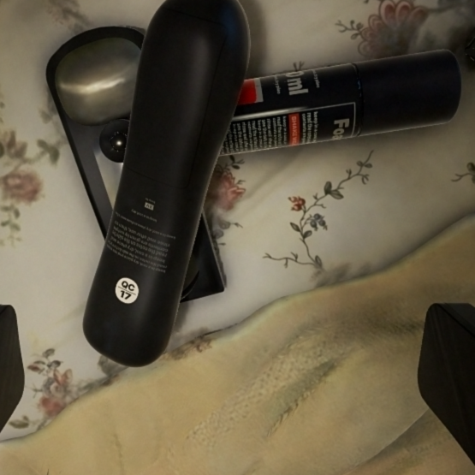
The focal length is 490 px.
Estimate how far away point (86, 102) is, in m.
0.250
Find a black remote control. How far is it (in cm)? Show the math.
Position in the image: (158, 198)
Edge pixels: (123, 164), (208, 185)
Size in pixels = sqrt((208 - 123)**2 + (185 - 164)**2) = 88 px
Actual size ~ 4.2 cm
Depth = focal length * actual size / size in pixels = 490 * 4.2 / 88 = 23.4 cm
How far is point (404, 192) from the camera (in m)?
0.262
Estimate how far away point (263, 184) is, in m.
0.272
